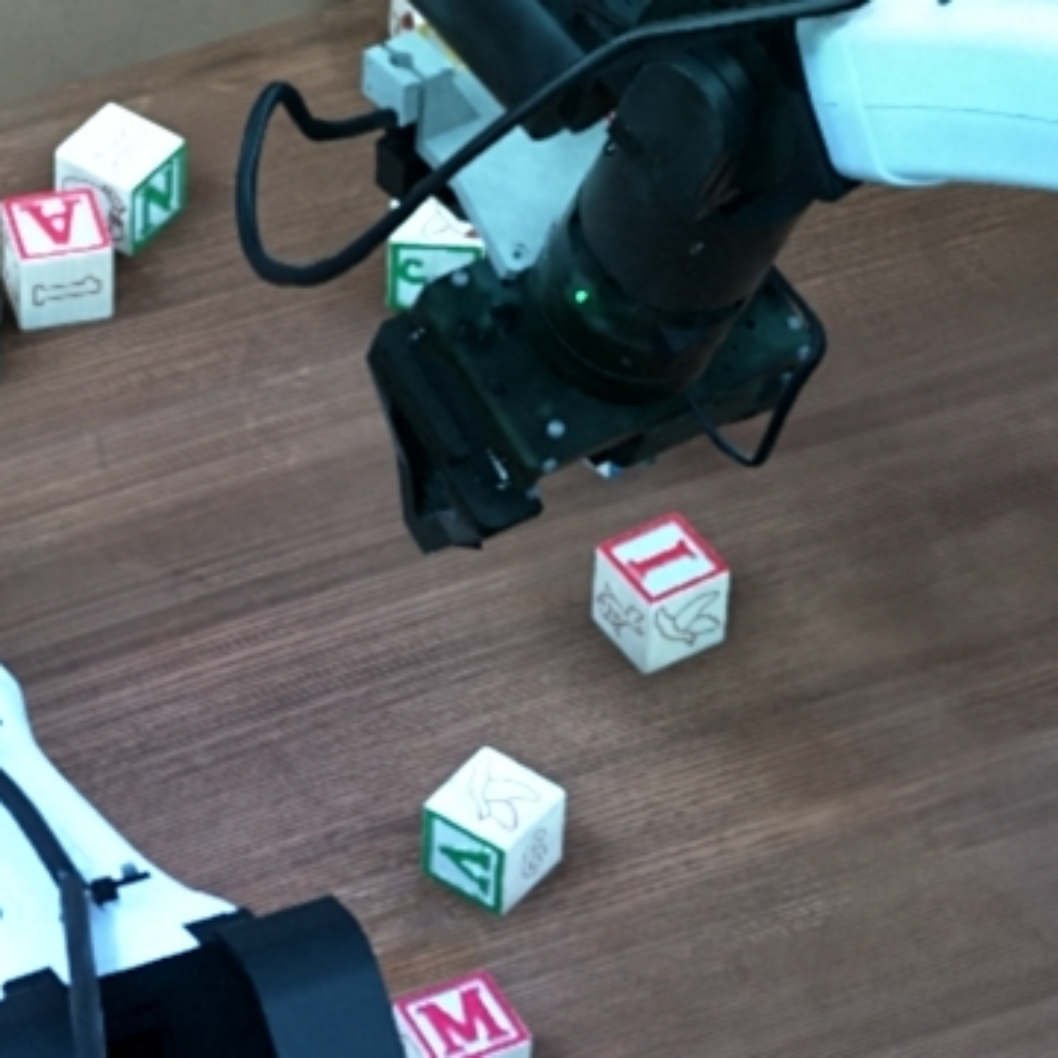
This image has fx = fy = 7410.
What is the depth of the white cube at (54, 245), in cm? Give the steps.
True size ≈ 4.1 cm
Edges: (47, 194), (66, 322)
Apparent size = √((66 - 47)² + (322 - 194)²) = 129 px
Distance from the camera = focal length · true size / apparent size = 7410 · 4.1 / 129 = 235.5 cm
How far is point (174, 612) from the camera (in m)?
2.249
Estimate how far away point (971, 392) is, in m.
2.337
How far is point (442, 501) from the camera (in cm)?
214.0
